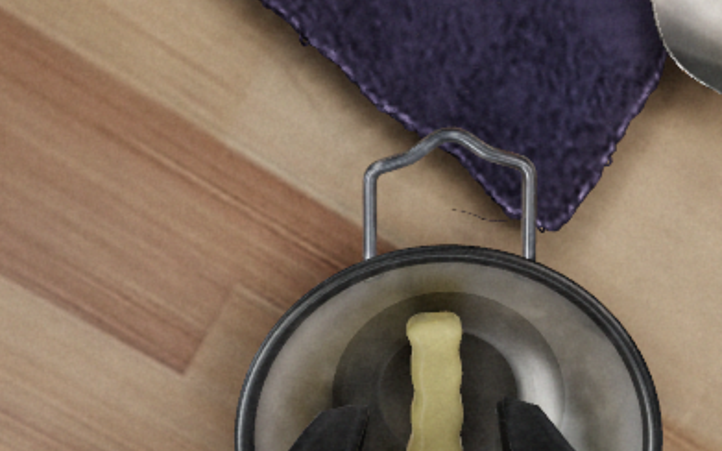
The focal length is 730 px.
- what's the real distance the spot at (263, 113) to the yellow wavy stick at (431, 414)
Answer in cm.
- They're about 8.5cm apart.
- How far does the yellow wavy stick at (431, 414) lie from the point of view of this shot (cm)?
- About 17.8cm.
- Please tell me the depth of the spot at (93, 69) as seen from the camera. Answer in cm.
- It's roughly 18.5cm from the lens.
